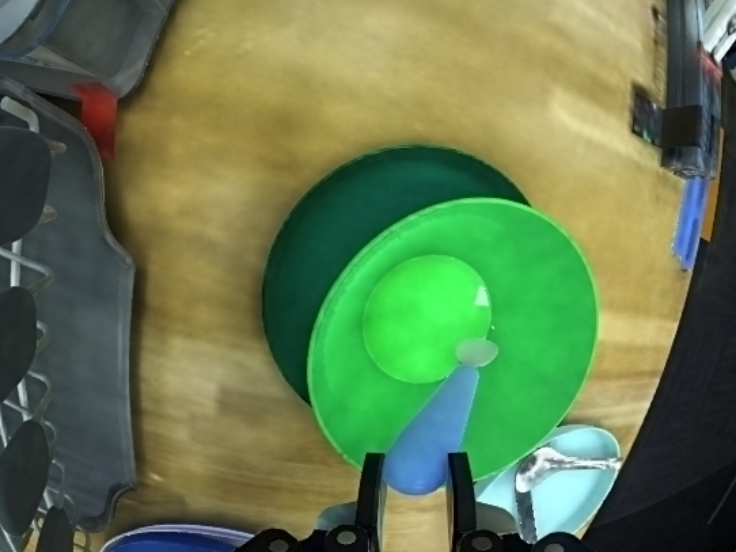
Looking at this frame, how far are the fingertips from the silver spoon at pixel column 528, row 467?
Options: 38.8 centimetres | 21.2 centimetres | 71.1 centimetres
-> 21.2 centimetres
